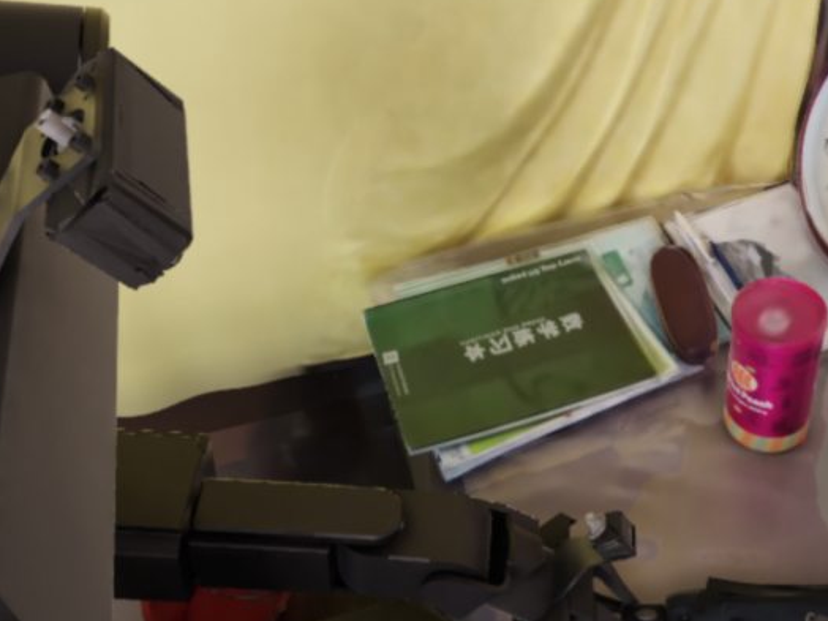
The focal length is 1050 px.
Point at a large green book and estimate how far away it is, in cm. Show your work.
Pixel: (531, 359)
Edges: (385, 383), (623, 312)
Span in pixels = sqrt((623 - 385)^2 + (383 - 312)^2) = 248 px
Real span: about 25.7 cm
Depth = focal length * real span / span in pixels = 1050 * 25.7 / 248 = 108.8 cm
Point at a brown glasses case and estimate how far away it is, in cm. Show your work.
Pixel: (683, 294)
Edges: (657, 313), (710, 297)
Span in pixels = sqrt((710 - 657)^2 + (313 - 297)^2) = 55 px
Real span: about 5.8 cm
Depth = focal length * real span / span in pixels = 1050 * 5.8 / 55 = 110.7 cm
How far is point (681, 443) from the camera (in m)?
1.01
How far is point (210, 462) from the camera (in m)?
0.81
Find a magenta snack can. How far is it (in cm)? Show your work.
Pixel: (775, 378)
Edges: (726, 385), (813, 398)
Span in pixels = sqrt((813 - 726)^2 + (398 - 385)^2) = 88 px
Real span: about 7.7 cm
Depth = focal length * real span / span in pixels = 1050 * 7.7 / 88 = 91.9 cm
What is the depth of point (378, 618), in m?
1.14
